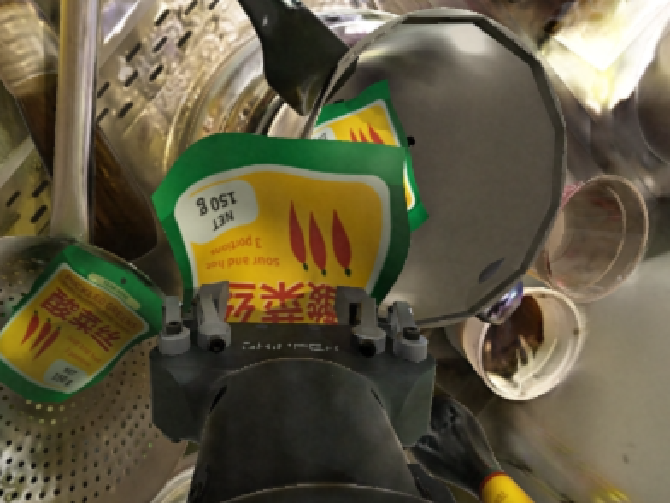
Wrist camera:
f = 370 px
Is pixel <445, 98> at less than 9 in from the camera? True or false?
False
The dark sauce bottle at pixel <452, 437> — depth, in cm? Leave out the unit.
44.3
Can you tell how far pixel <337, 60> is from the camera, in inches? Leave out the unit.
10.7
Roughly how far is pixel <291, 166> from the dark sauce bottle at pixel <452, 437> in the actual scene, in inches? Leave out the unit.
15.1
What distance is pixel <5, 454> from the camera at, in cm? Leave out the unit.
32.4
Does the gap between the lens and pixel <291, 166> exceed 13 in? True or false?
False
